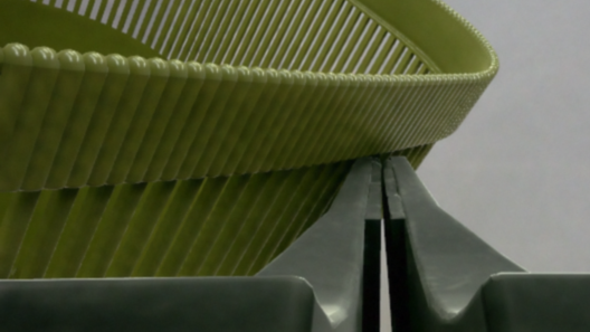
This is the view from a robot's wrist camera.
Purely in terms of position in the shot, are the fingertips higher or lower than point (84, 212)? Higher
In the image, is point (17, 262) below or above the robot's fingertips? Below
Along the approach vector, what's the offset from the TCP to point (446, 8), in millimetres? 93 mm
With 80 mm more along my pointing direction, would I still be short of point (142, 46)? Yes
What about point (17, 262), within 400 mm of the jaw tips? Yes
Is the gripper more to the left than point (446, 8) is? Yes
